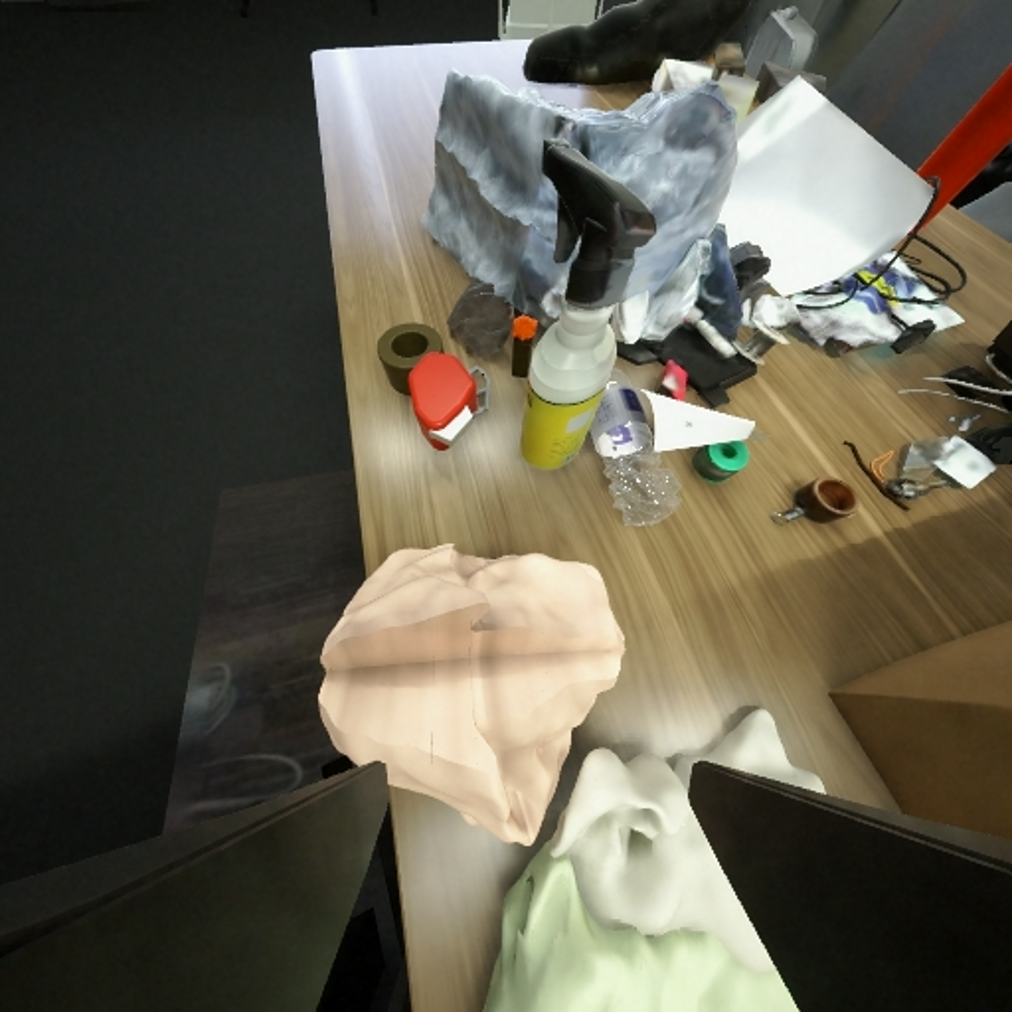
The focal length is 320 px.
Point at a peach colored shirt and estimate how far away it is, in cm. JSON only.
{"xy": [396, 639], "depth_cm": 19.5}
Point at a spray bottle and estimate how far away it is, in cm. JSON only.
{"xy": [564, 423], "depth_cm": 30.1}
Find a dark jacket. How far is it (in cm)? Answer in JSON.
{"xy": [623, 44], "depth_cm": 81.1}
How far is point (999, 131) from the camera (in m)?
0.49
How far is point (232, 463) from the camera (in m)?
1.16
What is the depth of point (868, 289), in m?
0.46
